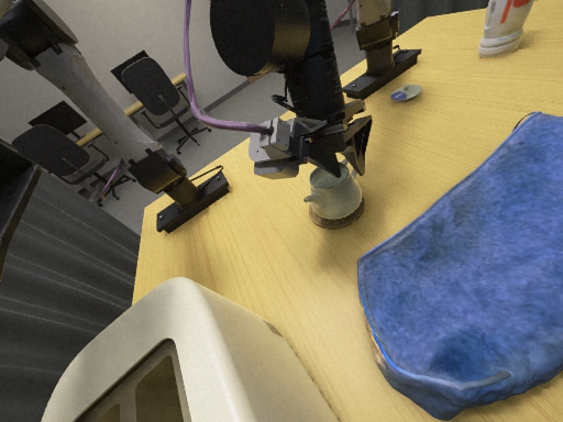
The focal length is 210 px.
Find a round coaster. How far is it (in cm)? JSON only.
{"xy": [327, 225], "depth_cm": 34.0}
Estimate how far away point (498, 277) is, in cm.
19.5
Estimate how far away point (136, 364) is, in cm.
13.7
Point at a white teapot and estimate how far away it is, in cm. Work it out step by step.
Location: (341, 199)
Edges: (303, 200), (357, 183)
Size in the image = sqrt((357 - 303)^2 + (200 - 183)^2) = 57 px
Physical size: about 9.0 cm
Depth = focal length * physical size / size in the image = 210 * 9.0 / 57 = 33.2 cm
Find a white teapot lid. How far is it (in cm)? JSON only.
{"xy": [414, 92], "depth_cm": 46.0}
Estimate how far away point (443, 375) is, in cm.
15.2
